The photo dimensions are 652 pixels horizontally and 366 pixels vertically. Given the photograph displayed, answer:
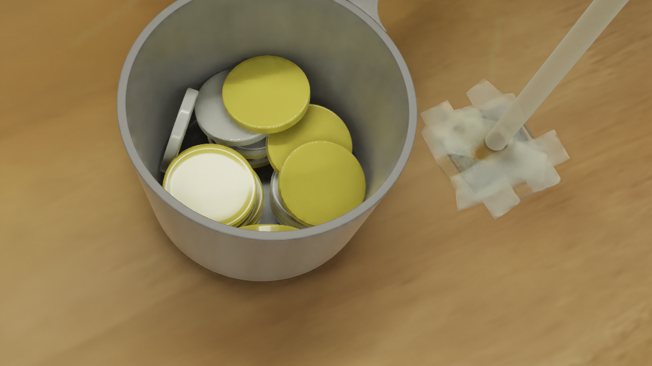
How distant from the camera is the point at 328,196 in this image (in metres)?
0.29

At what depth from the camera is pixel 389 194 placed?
1.026 feet

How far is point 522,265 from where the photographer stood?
1.009 feet

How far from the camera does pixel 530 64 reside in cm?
34.3

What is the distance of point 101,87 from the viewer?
317 mm

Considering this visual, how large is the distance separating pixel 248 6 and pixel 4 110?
96 mm

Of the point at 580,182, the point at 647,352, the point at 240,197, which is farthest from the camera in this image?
the point at 580,182

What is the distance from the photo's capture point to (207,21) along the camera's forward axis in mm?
279

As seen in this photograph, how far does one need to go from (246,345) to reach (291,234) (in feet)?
0.20

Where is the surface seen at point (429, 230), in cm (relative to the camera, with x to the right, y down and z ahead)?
(3.6, 1.6, 30.9)

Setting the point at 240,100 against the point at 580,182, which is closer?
the point at 240,100

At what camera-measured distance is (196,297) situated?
289mm

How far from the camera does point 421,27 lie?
1.127ft

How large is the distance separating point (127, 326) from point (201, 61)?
8.9cm

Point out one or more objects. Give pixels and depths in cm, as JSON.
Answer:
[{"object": "yellow disc", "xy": [250, 99], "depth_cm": 29.3}, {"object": "white disc", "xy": [189, 96], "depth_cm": 28.5}, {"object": "white stick", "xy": [599, 13], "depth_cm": 25.0}]

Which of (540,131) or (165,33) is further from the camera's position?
(540,131)

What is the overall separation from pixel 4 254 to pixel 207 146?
0.244ft

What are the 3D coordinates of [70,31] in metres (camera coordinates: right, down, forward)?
(-0.092, -0.055, 0.324)
